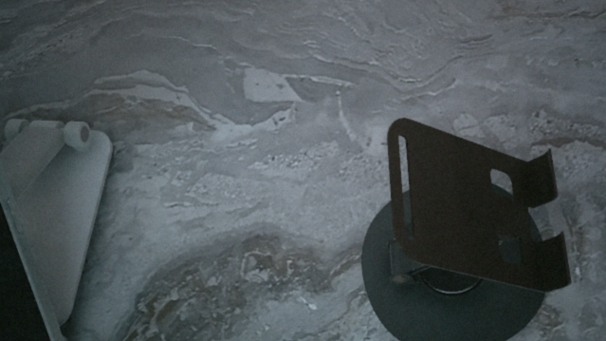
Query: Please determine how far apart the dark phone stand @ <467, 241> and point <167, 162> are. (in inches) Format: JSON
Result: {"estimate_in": 7.5}
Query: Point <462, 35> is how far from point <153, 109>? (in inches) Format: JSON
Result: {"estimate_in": 6.8}
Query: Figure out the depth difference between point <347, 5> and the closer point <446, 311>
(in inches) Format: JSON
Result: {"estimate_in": 3.2}
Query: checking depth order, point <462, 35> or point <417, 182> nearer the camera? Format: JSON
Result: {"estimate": "point <417, 182>"}
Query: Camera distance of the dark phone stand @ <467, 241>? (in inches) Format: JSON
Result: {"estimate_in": 12.2}
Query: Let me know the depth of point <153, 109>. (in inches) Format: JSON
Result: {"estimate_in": 18.0}
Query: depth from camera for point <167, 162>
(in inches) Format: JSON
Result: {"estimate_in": 17.4}
